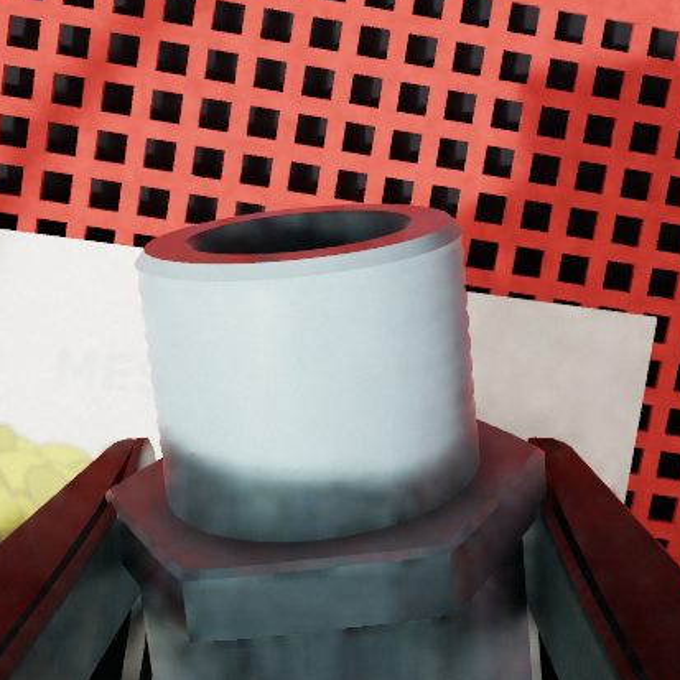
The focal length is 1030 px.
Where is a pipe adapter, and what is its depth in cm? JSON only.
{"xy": [344, 591], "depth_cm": 6.9}
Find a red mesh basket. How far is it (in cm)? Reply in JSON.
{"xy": [35, 346], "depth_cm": 17.4}
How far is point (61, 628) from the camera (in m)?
0.067
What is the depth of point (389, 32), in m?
0.179
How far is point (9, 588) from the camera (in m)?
0.068
